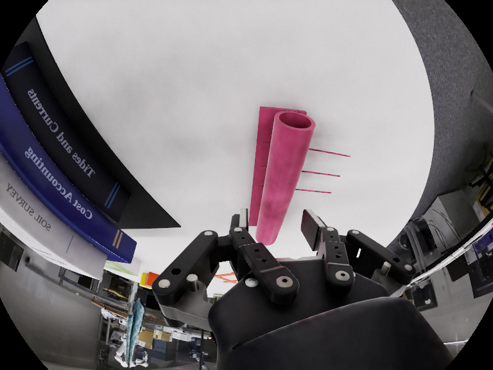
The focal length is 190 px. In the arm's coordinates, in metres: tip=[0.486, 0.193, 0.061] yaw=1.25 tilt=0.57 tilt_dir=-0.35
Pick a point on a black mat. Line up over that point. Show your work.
Black mat: at (133, 216)
Where the gripper would land: (274, 209)
Offset right in the image: about -0.202 m
Offset up in the image: about -0.085 m
Image right, in the arm's axes = (cos(yaw), sin(yaw)) = (cos(1.25), sin(1.25)) = (0.315, 0.949)
Image up, in the arm's axes = (-sin(yaw), cos(yaw)) = (-0.949, 0.315)
Move = offset right * image right + offset up * image up = -0.202 * (0.315, 0.949) + (-0.085) * (-0.949, 0.315) = (0.017, -0.218) m
Target = tip + move = (0.486, 0.193) + (0.017, -0.218) = (0.503, -0.025) m
Distance to move = sqrt(0.017^2 + (-0.218)^2) = 0.219 m
Lined up before the move (within 0.02 m)? 0.219 >= 0.02, so no
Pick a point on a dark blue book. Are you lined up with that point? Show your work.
Dark blue book: at (110, 189)
Where the gripper would land: (274, 209)
Offset right in the image: about -0.182 m
Offset up in the image: about 0.005 m
Image right, in the arm's axes = (cos(yaw), sin(yaw)) = (cos(1.25), sin(1.25)) = (0.315, 0.949)
Image up, in the arm's axes = (-sin(yaw), cos(yaw)) = (-0.949, 0.315)
Move = offset right * image right + offset up * image up = -0.182 * (0.315, 0.949) + 0.005 * (-0.949, 0.315) = (-0.062, -0.171) m
Target = tip + move = (0.486, 0.193) + (-0.062, -0.171) = (0.424, 0.022) m
Distance to move = sqrt((-0.062)^2 + (-0.171)^2) = 0.182 m
Lined up (within 0.02 m)? 0.182 >= 0.02, so no
